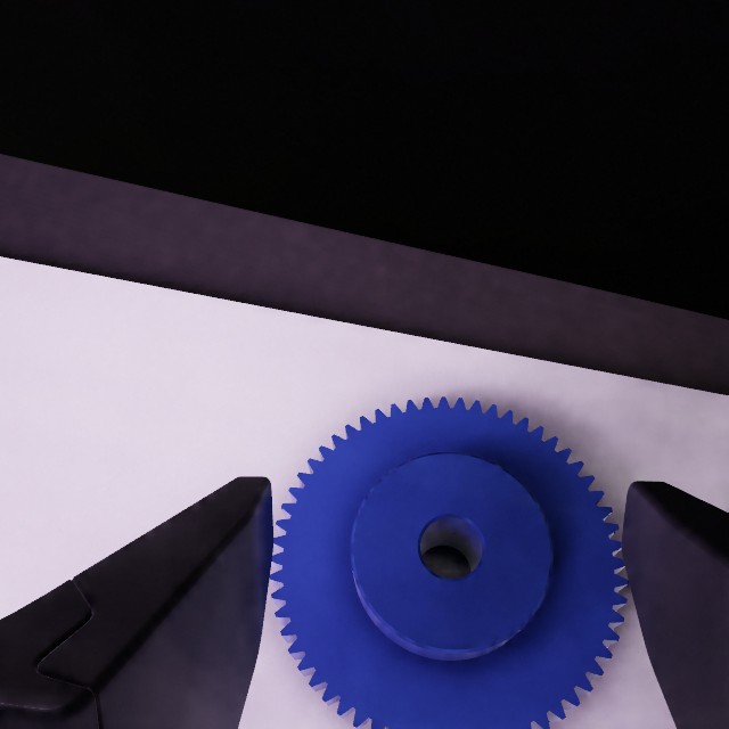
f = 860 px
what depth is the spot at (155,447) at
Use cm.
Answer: 17.1 centimeters
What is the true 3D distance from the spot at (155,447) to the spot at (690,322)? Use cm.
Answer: 11.7 centimeters
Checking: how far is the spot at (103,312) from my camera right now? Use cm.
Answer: 18.4 centimeters
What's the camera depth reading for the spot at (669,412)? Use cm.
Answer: 17.2 centimeters
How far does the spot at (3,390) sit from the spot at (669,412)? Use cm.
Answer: 13.6 centimeters
